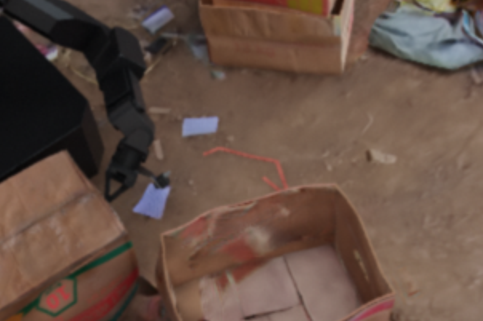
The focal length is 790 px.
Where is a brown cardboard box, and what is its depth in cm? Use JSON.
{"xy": [248, 246], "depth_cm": 188.9}
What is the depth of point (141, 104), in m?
1.722
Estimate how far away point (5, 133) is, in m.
2.057
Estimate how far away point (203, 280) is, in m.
1.931
